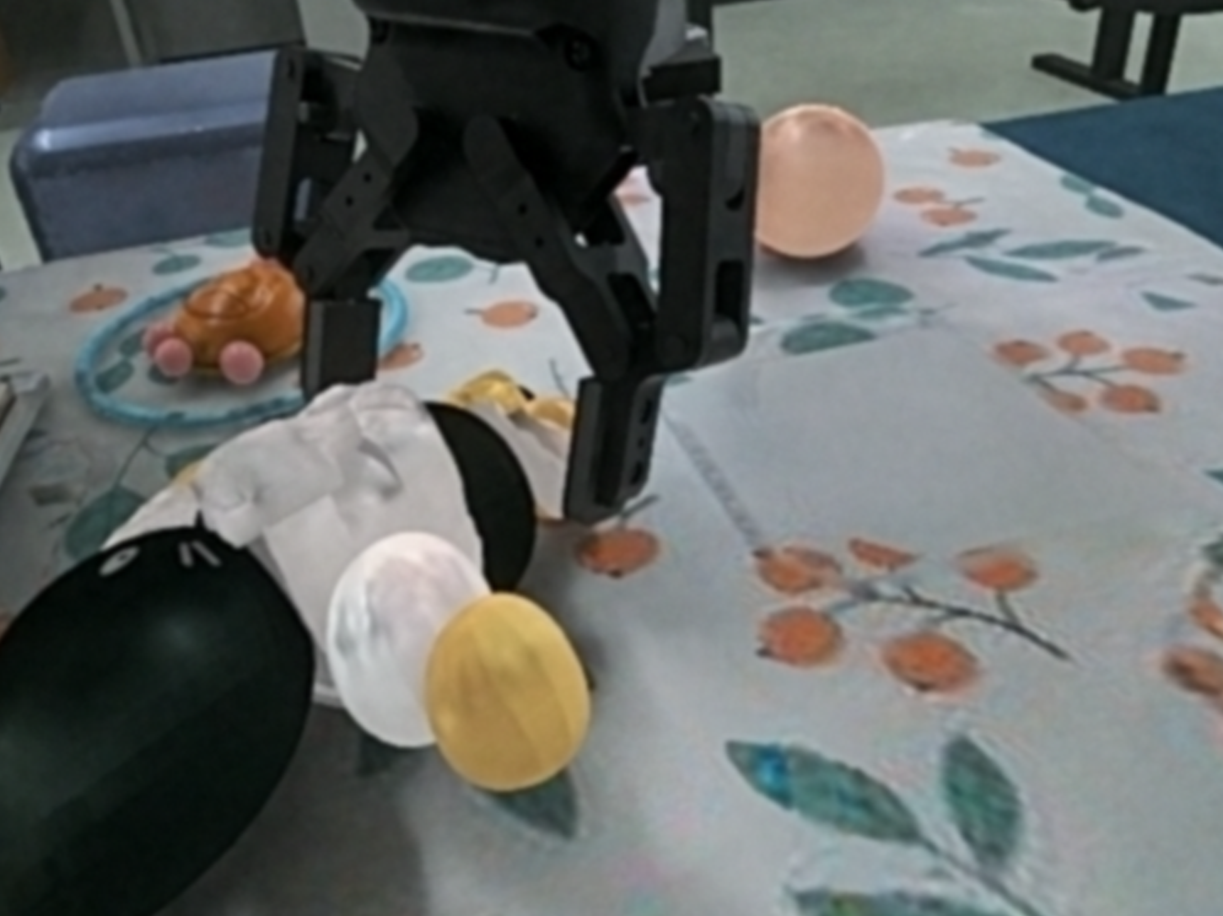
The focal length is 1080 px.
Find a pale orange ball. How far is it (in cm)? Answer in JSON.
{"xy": [826, 190], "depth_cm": 43.4}
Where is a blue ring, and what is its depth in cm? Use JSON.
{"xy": [222, 418], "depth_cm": 38.4}
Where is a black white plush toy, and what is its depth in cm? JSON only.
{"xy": [430, 502], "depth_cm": 24.3}
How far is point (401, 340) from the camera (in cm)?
43.4
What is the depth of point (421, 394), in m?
0.396
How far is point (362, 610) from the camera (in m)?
0.203
